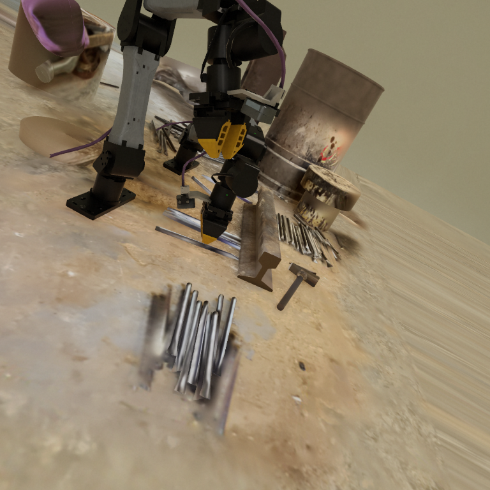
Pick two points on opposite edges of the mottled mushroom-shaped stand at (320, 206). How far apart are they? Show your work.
Actual span ≈ 23.4 cm
Edge pixels: (311, 227), (337, 174)
Span in pixels = √((337 − 311)² + (227 − 174)²) = 59 px
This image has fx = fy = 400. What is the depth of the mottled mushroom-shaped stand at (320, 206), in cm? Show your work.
Depth = focal length × actual span ÷ span in pixels = 400 × 23.4 ÷ 59 = 158.6 cm
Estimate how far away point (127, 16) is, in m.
0.770
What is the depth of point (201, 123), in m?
0.637
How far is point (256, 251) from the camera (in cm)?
103.8
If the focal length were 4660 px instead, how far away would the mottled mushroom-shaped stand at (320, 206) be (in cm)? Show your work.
Depth = focal length × actual span ÷ span in pixels = 4660 × 23.4 ÷ 59 = 1848.2 cm
